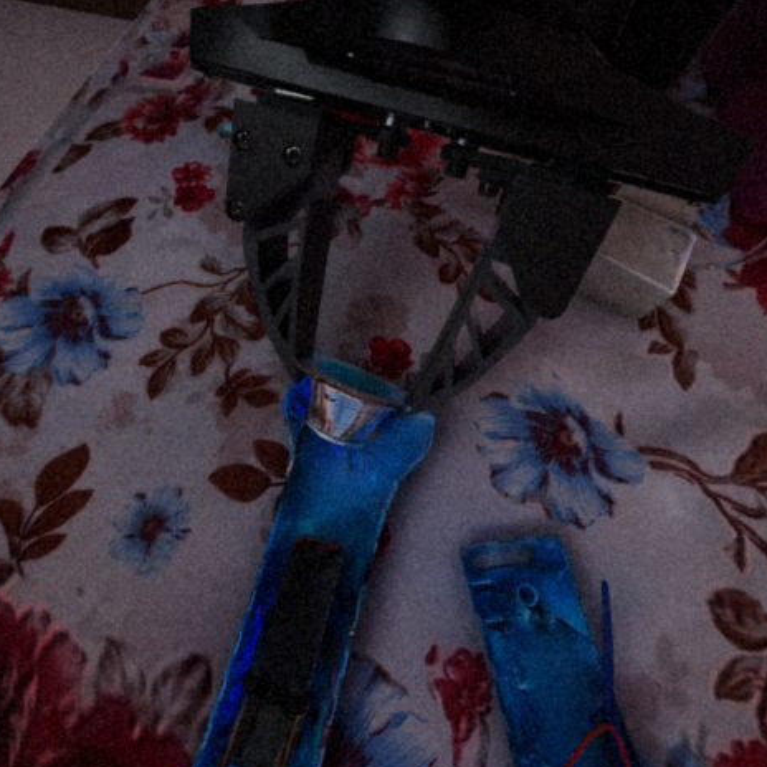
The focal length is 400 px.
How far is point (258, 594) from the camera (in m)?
0.147
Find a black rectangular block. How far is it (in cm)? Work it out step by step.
Location: (303, 614)
Edge pixels: (272, 606), (325, 620)
Apparent span = √((325 − 272)² + (620 − 606)²) = 55 px
Physical span ≈ 1.7 cm
Depth = focal length × physical span ÷ apparent span = 400 × 1.7 ÷ 55 = 12.4 cm
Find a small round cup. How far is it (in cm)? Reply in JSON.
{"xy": [341, 414], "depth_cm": 14.9}
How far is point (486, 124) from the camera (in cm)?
10.3
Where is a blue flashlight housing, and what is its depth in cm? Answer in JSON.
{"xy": [513, 582], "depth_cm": 15.5}
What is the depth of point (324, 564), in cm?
13.4
